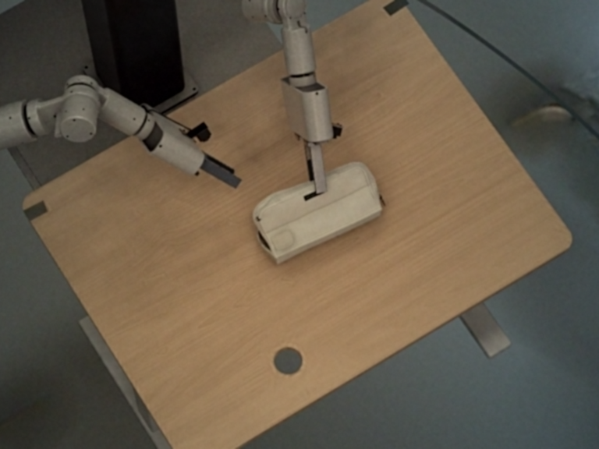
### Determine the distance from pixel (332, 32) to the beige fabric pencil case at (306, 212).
40 cm

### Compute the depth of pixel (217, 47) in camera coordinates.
436 cm

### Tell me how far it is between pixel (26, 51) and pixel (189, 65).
34 cm

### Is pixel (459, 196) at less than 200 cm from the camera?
No

